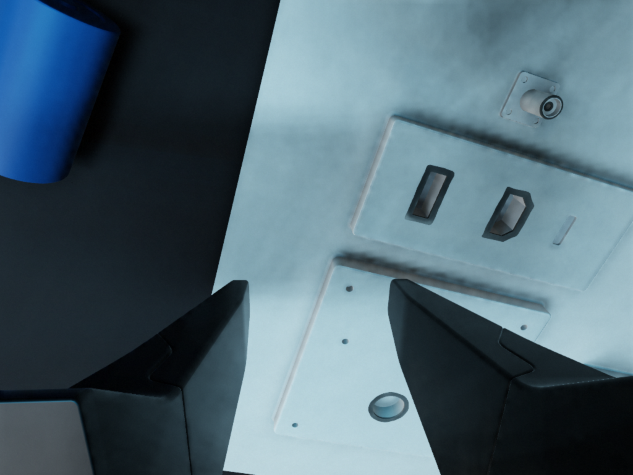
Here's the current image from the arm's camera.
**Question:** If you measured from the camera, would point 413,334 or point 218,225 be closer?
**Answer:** Point 413,334.

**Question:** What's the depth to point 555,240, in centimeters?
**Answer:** ~18.8 centimetres.

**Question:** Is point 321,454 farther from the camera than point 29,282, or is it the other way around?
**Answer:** Point 321,454.

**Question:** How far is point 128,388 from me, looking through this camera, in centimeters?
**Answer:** ~5.7 centimetres.

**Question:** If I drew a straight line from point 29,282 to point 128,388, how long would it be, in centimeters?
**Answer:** ~17.6 centimetres.

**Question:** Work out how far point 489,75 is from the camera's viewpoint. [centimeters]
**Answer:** ~16.2 centimetres.

